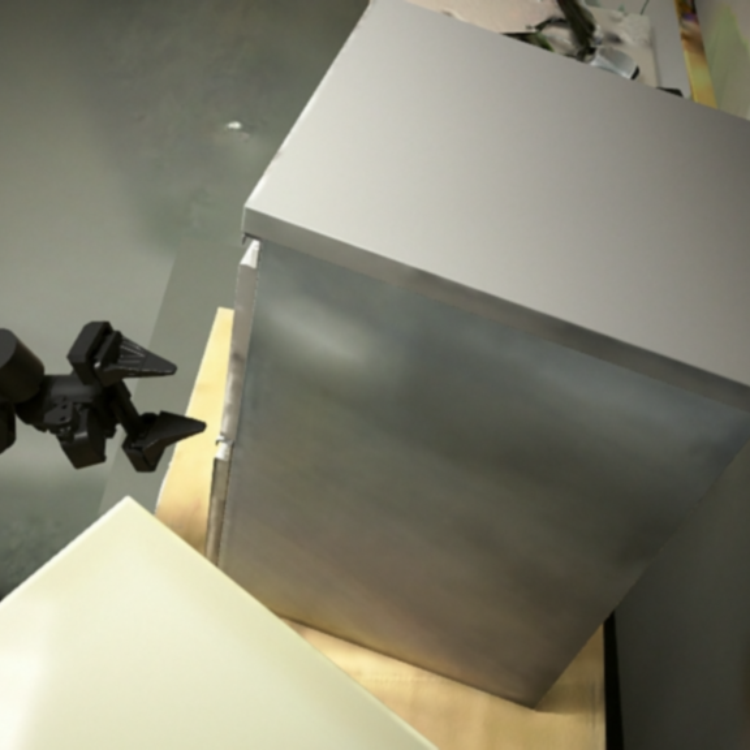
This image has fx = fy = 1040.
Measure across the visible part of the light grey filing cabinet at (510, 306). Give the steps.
Actual size ≈ 75.5 cm
Opposite edges: (388, 657), (594, 66)
Size in the image = √((594 − 388)² + (657 − 66)²) = 626 px
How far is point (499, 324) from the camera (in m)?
0.87
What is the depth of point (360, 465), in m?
1.07
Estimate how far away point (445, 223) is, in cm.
89.1
